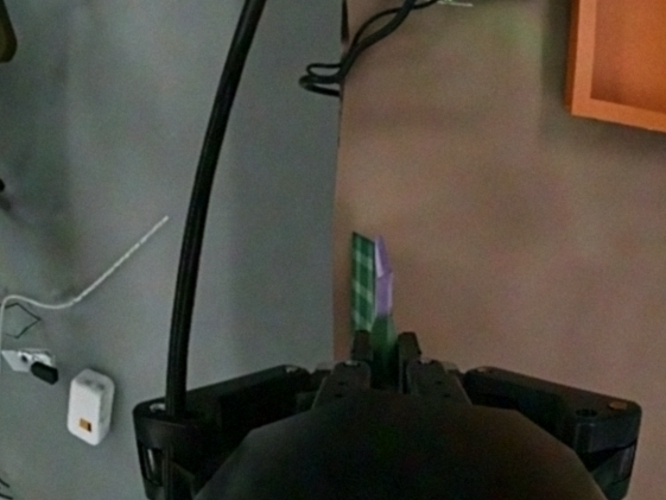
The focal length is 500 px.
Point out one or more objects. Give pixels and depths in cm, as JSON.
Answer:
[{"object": "tub", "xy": [651, 2], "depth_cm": 52.0}, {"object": "white case", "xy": [92, 391], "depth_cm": 145.2}]

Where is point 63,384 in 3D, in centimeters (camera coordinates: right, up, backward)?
(-96.9, -48.6, -157.7)

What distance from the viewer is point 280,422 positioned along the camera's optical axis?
7.0cm

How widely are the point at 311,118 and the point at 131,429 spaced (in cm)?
121.4

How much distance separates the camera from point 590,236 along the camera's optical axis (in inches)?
23.84

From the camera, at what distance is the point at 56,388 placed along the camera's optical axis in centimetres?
158.6

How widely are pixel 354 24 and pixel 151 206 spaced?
3.307ft

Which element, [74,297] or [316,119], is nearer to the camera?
[316,119]

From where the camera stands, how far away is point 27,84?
4.423ft

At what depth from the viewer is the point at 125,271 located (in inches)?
57.18

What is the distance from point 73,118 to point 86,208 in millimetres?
280

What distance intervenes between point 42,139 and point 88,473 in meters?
1.241

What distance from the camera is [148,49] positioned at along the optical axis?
129.6 centimetres

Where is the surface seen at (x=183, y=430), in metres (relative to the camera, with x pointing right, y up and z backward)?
(-0.035, -0.042, -0.107)

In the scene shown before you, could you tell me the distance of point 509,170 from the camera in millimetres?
597

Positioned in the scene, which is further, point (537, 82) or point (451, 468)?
point (537, 82)

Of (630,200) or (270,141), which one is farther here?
(270,141)

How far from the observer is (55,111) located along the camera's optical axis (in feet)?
4.461
